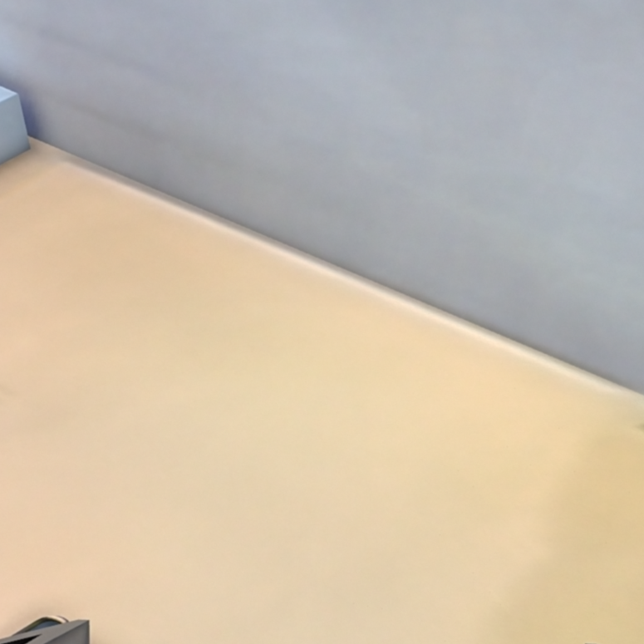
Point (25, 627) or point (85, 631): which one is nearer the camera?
Point (85, 631) is the nearer one.

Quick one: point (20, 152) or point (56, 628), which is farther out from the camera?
Point (20, 152) is farther.

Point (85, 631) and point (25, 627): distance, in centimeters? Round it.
About 18 cm apart.

